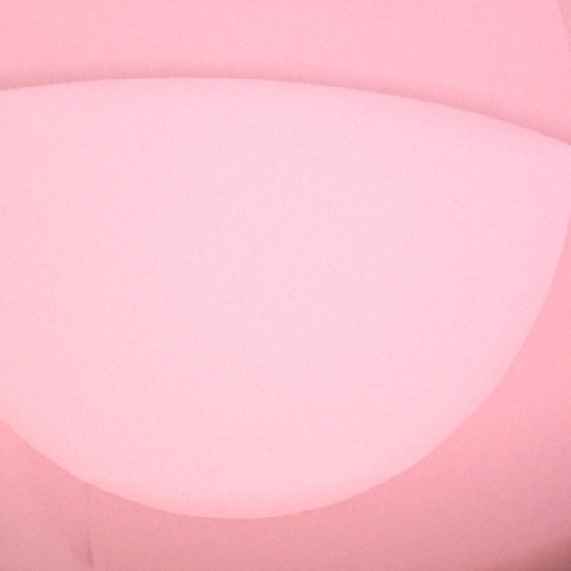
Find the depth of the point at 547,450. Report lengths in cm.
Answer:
1.8 cm from the camera.
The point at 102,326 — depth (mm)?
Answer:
The point at 102,326 sits about 24 mm away.
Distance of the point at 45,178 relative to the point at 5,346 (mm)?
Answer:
The distance is about 23 mm.
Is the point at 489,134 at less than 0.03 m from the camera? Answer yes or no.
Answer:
no
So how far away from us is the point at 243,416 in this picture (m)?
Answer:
0.020 m or so.
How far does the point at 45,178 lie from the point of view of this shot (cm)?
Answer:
Depth: 4.0 cm.
